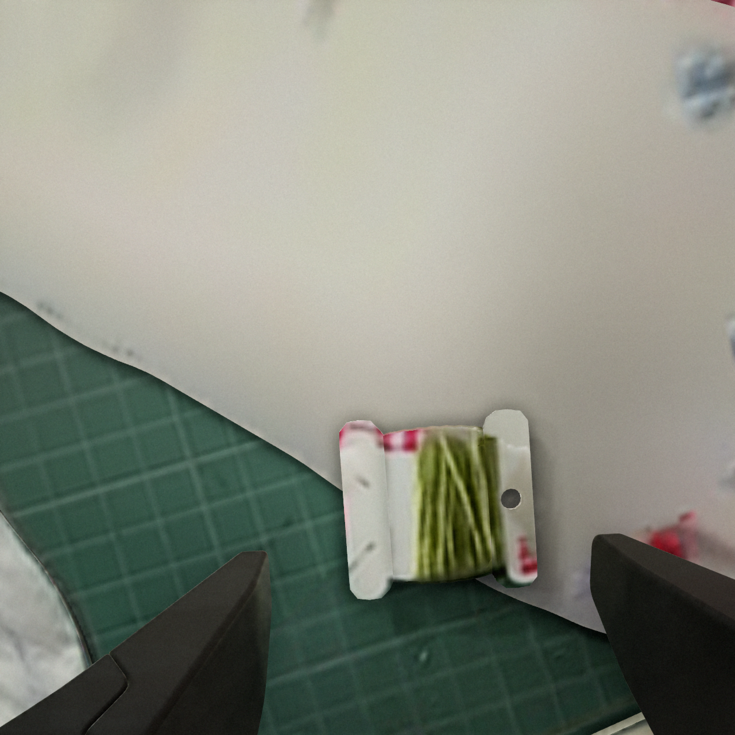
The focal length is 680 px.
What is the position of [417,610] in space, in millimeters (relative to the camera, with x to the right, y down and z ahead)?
(11, 53, 149)

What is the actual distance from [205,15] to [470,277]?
7.8cm

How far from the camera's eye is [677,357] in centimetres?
14.6

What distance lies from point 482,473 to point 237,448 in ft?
0.172

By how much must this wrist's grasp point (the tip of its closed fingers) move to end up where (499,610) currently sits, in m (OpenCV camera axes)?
(0.019, 0.021, 0.043)

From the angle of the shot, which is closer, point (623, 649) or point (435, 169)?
point (623, 649)

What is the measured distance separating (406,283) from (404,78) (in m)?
0.043

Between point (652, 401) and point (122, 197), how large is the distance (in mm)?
120

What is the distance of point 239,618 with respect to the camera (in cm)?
8.2

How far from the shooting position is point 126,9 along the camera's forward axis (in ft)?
0.455

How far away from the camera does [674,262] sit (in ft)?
0.476

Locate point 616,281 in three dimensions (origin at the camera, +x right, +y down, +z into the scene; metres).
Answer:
(0.053, -0.018, 0.145)

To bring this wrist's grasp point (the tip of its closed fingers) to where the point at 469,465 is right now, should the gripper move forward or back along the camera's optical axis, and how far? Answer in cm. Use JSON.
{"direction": "forward", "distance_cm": 3.1}

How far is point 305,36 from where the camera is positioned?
142mm

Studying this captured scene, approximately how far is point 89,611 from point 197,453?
41 millimetres

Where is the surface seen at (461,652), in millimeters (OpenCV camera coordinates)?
(21, 62, 150)

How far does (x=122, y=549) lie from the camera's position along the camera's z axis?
14.6cm

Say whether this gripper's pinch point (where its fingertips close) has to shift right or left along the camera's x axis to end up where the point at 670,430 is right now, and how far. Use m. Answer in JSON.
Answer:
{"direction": "right", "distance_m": 0.055}

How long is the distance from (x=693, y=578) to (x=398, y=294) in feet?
0.260

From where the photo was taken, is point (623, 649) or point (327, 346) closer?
point (623, 649)

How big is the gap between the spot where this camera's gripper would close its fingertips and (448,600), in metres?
0.047

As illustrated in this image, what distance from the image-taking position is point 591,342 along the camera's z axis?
0.477 ft

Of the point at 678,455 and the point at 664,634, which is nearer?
the point at 664,634

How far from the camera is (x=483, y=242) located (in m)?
0.144

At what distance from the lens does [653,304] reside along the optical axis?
0.145m
